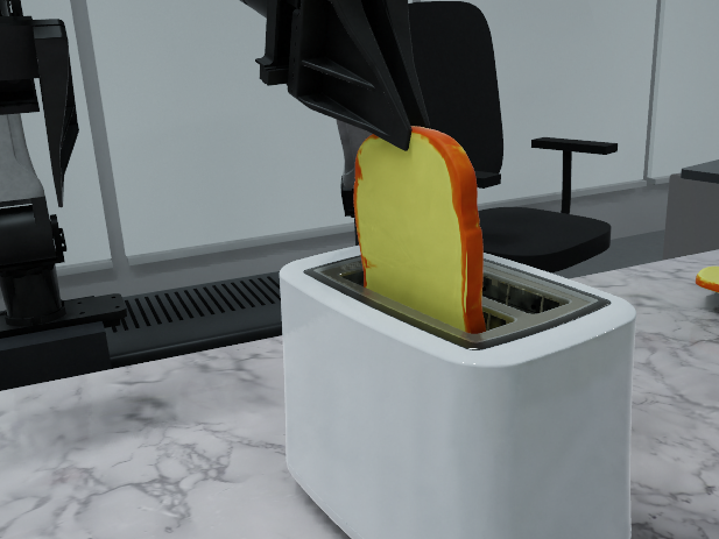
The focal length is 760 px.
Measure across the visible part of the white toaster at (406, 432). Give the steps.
True size ≈ 22.1 cm
Endpoints: (285, 430), (630, 438)
Size in the image = √((630 − 285)² + (438 − 430)²) = 345 px
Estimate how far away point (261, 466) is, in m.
0.582
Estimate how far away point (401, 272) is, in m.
0.439
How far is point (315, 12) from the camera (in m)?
0.408
